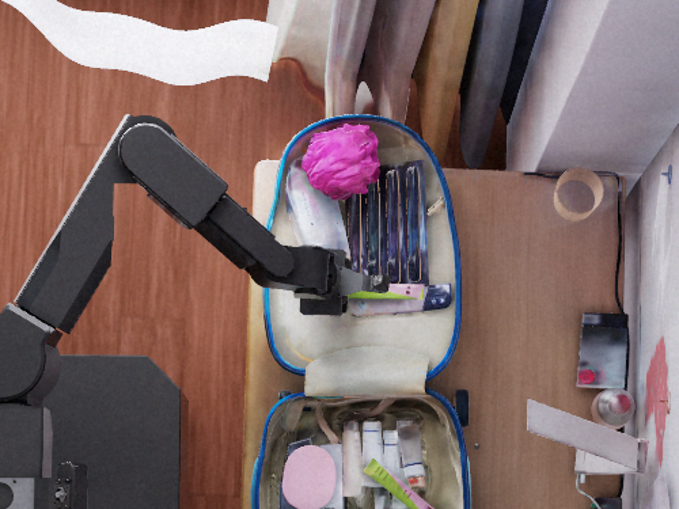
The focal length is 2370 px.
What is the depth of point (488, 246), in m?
3.755
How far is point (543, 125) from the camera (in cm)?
362.3
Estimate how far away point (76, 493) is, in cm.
333.2
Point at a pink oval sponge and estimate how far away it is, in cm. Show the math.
Pixel: (317, 479)
Opposite edges: (282, 477), (335, 477)
Apparent size = 335 - 282 = 53 px
True size ≈ 8.2 cm
Depth = focal length × true size / apparent size = 2370 × 8.2 / 53 = 366.7 cm
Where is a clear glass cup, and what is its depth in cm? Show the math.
Pixel: (583, 193)
Opposite edges: (558, 212), (595, 174)
Apparent size = √((595 - 558)² + (212 - 174)²) = 53 px
True size ≈ 8.6 cm
Depth = focal length × true size / apparent size = 2370 × 8.6 / 53 = 384.6 cm
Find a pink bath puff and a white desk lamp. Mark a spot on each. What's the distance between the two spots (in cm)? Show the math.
Pink bath puff: pixel (351, 167), depth ≈ 367.1 cm
White desk lamp: pixel (598, 441), depth ≈ 342.6 cm
Offset in the image plane ≈ 53.5 cm
Depth offset = 367.1 - 342.6 = 24.5 cm
Distance = √(offset in the image plane² + depth offset²) = √(53.5² + 24.5²) = 58.8 cm
